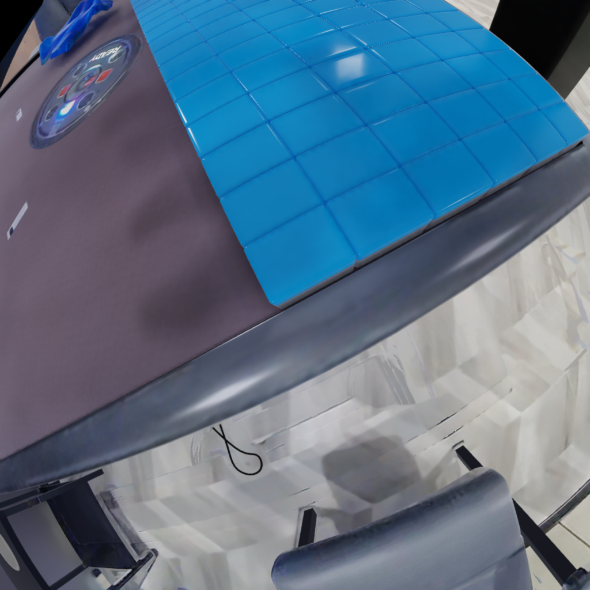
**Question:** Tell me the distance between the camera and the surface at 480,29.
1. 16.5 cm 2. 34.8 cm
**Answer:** 1

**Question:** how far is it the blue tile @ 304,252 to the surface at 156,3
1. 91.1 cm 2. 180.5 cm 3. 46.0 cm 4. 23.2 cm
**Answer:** 3

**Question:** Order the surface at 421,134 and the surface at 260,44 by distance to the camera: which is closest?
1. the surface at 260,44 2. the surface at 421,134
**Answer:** 2

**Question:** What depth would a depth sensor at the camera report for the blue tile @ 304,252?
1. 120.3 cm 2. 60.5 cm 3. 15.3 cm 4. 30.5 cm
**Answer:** 3

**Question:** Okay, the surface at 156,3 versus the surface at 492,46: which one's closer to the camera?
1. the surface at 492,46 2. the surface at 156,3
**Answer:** 1

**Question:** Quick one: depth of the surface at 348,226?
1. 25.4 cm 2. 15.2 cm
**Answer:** 2

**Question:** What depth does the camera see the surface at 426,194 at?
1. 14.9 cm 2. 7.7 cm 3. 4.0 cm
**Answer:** 1

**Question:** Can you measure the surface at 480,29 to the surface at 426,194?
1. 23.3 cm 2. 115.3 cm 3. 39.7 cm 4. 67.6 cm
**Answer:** 1

